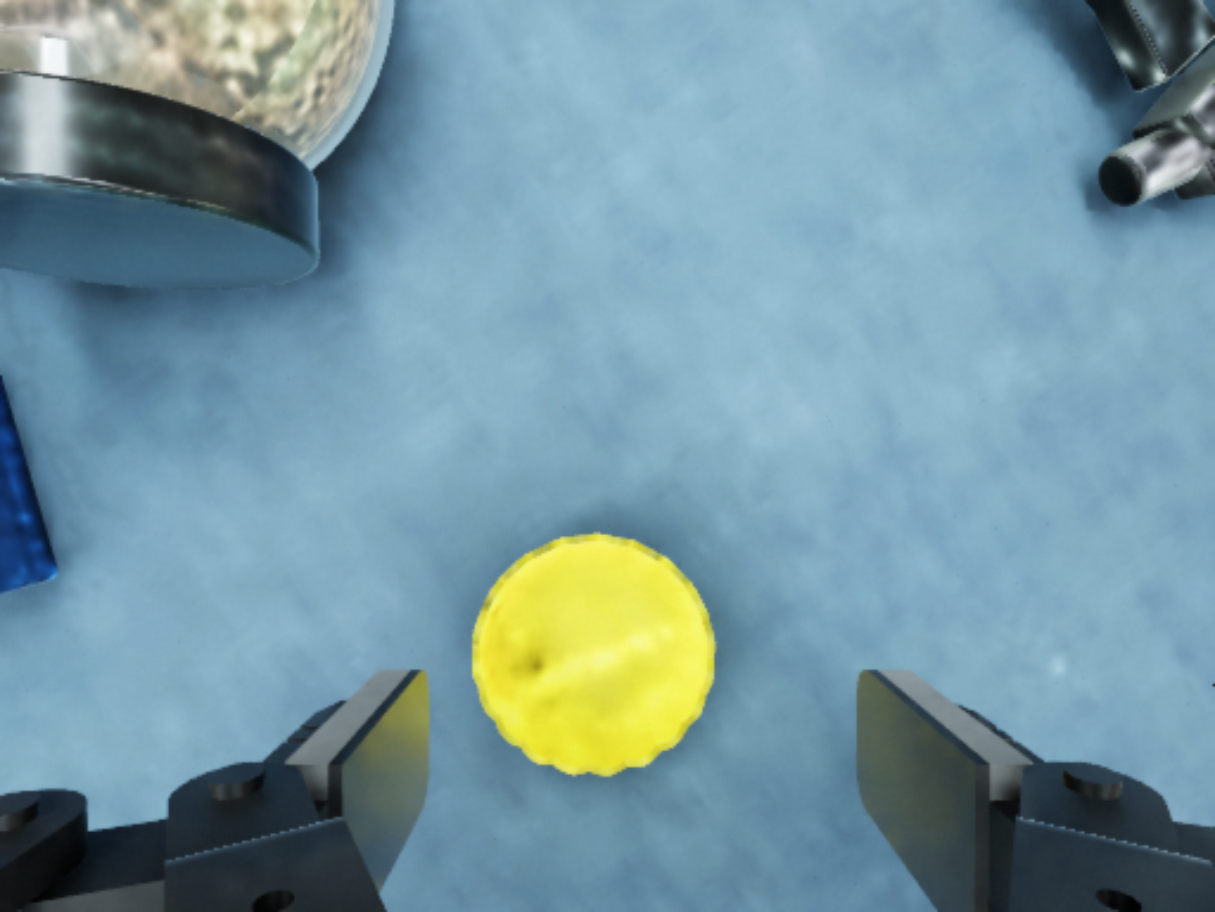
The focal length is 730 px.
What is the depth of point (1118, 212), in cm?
16.4
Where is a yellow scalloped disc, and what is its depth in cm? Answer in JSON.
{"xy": [627, 618], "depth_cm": 16.4}
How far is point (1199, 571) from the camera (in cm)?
16.7
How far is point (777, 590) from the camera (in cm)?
16.6
